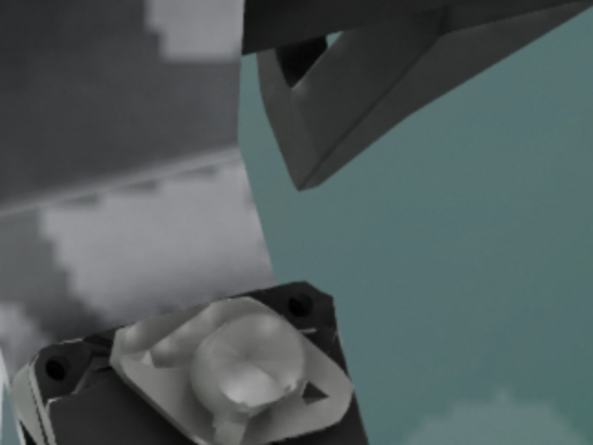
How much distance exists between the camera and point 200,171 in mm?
357

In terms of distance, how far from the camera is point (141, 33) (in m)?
0.364

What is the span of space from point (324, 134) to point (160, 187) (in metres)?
0.103

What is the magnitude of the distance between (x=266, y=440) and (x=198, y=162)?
1.38 inches

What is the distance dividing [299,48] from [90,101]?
0.372 feet

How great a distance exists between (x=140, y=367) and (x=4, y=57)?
0.141 feet

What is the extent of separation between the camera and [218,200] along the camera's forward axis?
35.7 cm

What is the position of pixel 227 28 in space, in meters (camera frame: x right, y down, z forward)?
(-0.006, -0.017, 0.365)

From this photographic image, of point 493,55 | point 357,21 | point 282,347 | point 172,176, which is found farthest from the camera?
point 493,55

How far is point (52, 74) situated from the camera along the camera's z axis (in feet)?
1.186

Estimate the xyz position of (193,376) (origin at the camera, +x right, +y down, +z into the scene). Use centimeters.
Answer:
(-0.8, 1.2, 33.0)

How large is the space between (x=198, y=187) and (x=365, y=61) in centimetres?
8.2

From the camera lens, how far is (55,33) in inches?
14.33

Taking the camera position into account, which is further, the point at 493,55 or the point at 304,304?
the point at 493,55

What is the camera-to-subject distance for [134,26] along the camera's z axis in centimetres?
36.5

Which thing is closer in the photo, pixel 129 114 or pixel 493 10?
pixel 129 114

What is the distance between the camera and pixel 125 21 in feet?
1.197

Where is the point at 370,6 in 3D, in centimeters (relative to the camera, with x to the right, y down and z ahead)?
(0.7, -2.1, 40.2)

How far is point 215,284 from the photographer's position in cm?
35.6

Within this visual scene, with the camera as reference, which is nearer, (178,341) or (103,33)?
(178,341)

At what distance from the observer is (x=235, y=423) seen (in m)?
0.326

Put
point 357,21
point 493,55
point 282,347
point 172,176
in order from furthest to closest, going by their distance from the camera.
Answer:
1. point 493,55
2. point 357,21
3. point 172,176
4. point 282,347

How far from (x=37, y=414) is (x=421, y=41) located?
0.090m
